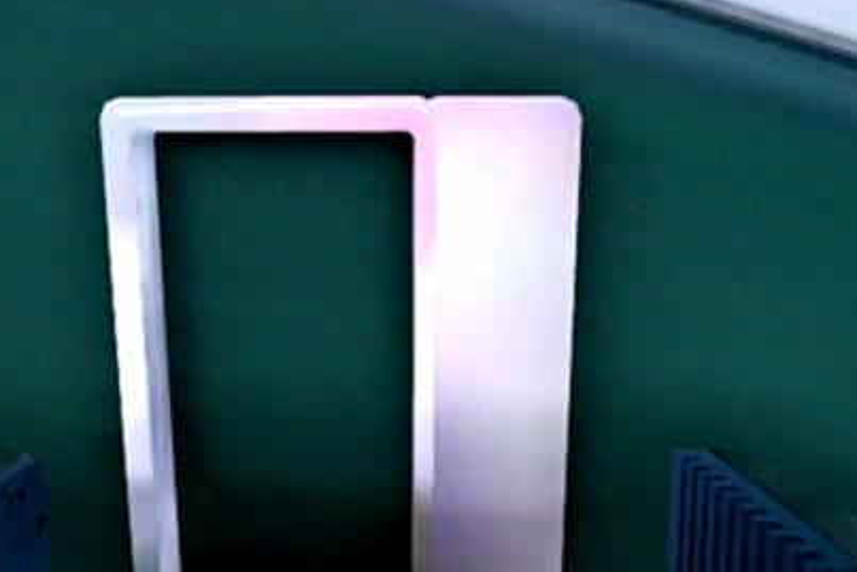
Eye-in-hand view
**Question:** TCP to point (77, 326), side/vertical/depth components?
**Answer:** Left by 4.1 centimetres / up by 2.4 centimetres / forward by 2.6 centimetres

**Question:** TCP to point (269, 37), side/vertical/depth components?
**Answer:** Left by 1.3 centimetres / up by 6.2 centimetres / forward by 2.0 centimetres

